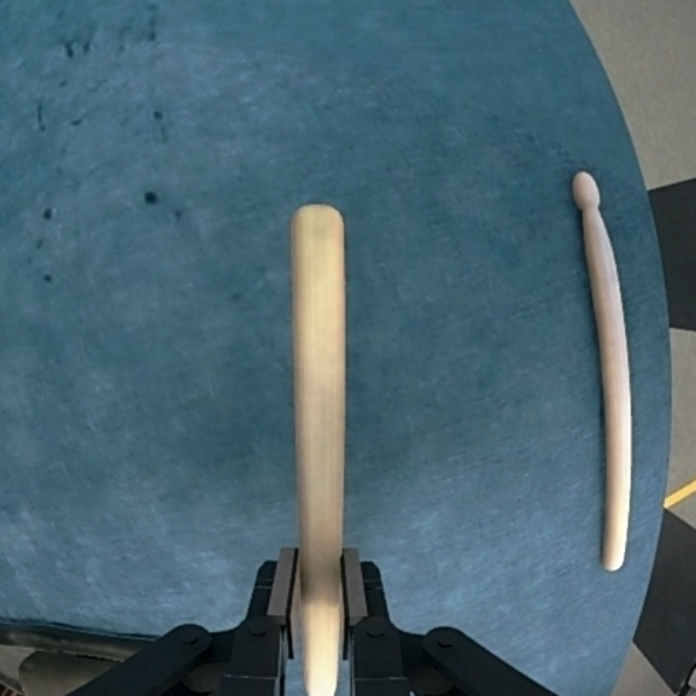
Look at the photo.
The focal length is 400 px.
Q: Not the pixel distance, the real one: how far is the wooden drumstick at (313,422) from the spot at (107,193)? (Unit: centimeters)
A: 14.6
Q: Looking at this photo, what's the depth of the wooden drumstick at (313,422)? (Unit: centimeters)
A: 11.2
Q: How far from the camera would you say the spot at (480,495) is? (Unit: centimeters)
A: 18.7
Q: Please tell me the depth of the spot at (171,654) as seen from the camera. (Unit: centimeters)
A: 7.3
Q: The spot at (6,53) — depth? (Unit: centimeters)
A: 13.4
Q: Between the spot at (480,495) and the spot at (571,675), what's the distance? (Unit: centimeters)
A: 23.9
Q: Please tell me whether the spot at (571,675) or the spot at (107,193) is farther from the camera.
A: spot at (571,675)
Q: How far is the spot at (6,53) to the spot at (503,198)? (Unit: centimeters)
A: 30.6
